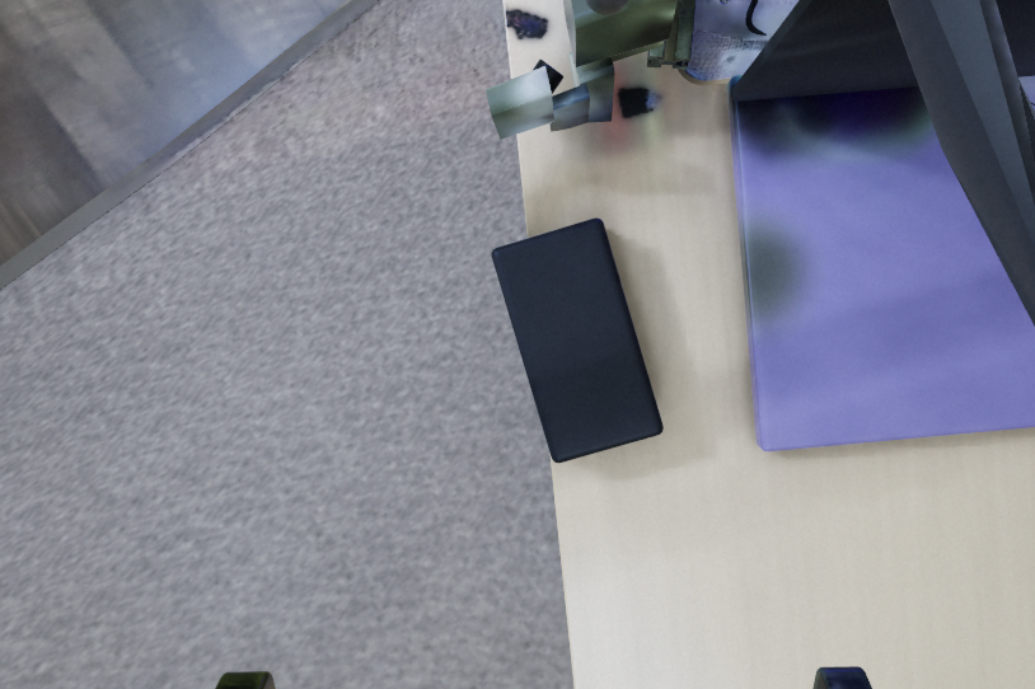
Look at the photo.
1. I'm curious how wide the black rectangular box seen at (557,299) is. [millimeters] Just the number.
74
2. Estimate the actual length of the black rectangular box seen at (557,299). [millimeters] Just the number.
144
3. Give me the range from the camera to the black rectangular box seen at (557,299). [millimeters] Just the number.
488
